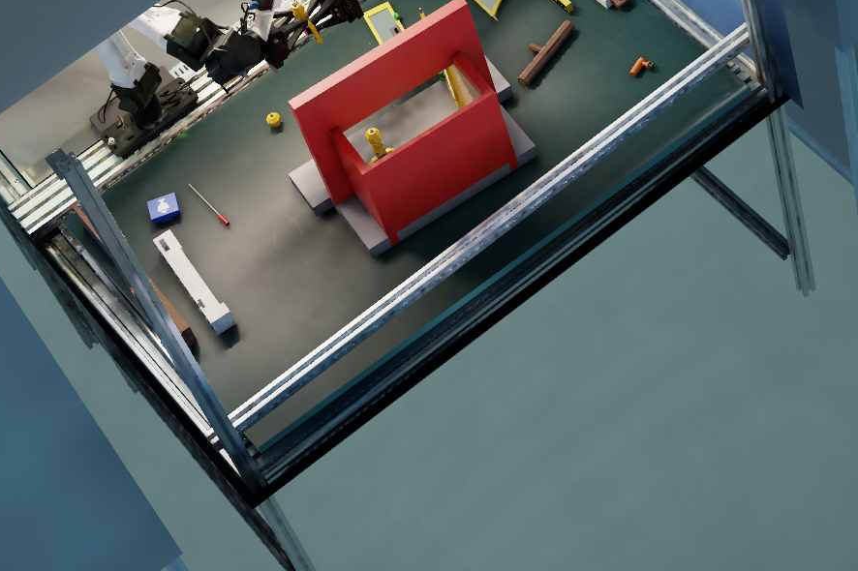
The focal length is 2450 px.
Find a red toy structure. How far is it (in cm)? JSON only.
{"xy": [466, 154], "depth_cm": 442.1}
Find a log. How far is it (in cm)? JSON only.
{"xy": [553, 44], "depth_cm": 464.6}
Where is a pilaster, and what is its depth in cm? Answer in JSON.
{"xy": [172, 247], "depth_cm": 456.2}
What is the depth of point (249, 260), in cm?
455.4
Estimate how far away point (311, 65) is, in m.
4.79
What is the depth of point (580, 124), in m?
4.55
